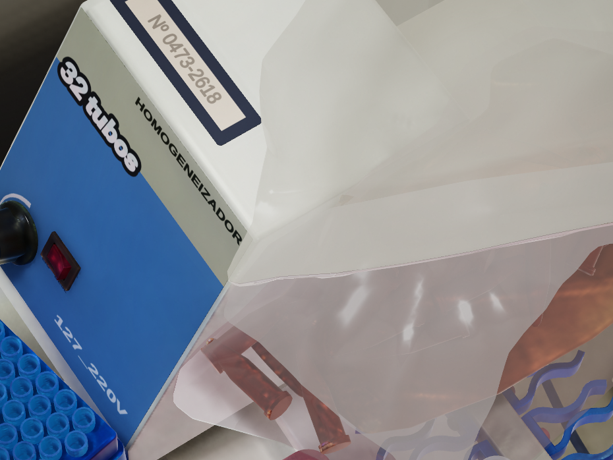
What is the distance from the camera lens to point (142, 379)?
42.53 inches

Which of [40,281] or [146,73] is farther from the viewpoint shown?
[40,281]

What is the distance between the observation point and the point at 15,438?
1068mm

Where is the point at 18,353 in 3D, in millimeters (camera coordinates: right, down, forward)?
(-121, 52, 1086)

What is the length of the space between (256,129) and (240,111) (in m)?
0.010

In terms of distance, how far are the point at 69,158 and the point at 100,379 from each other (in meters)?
0.097

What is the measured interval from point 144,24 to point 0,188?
0.121 metres

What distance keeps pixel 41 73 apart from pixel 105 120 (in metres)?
0.157

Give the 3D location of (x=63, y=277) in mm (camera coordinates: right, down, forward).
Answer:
(-103, 20, 1101)

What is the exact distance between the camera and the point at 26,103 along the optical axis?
1.221 meters

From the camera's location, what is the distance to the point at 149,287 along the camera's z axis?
106.2cm

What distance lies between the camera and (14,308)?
1.178 metres

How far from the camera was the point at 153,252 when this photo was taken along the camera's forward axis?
105.4cm

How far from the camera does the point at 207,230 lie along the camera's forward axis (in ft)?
3.365

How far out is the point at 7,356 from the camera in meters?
1.086

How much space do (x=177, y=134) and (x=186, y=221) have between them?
0.116 feet

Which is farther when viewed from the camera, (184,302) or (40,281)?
(40,281)

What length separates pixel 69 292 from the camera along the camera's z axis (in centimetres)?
110.4

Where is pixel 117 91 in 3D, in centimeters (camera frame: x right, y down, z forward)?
(-7.7, -5.6, 104.8)

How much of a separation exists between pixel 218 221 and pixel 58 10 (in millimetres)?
195

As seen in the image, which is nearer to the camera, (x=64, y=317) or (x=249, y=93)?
(x=249, y=93)
